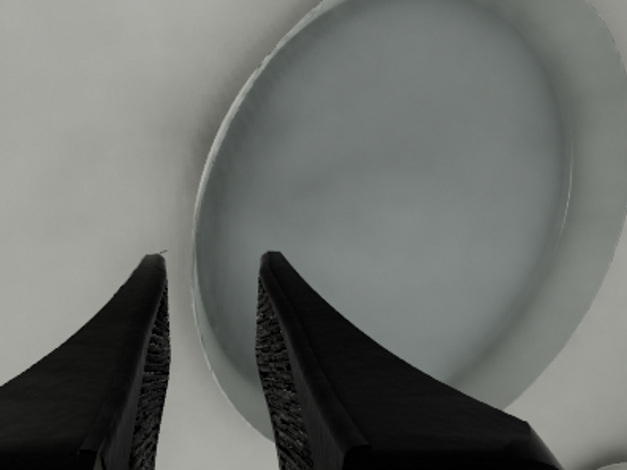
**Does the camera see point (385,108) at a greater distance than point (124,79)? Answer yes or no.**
Yes

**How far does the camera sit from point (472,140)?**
About 7.5 inches

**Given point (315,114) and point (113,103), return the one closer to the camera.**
Point (113,103)

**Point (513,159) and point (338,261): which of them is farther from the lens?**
Point (513,159)

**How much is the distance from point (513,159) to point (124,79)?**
About 6.3 inches

